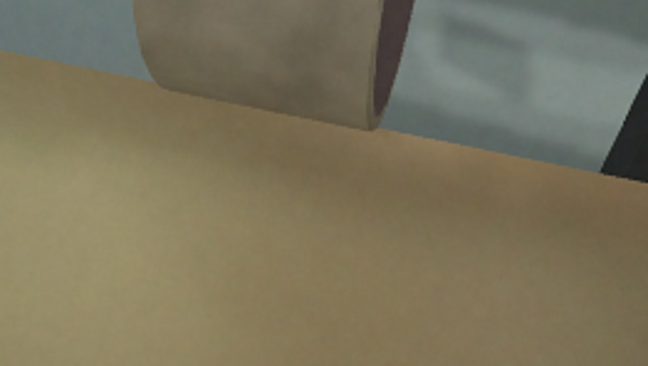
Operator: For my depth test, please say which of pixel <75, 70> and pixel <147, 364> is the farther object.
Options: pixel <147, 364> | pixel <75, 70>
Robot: pixel <75, 70>
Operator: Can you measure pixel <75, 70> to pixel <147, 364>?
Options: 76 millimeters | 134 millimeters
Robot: 76 millimeters
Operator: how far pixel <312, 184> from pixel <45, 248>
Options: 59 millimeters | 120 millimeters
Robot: 59 millimeters
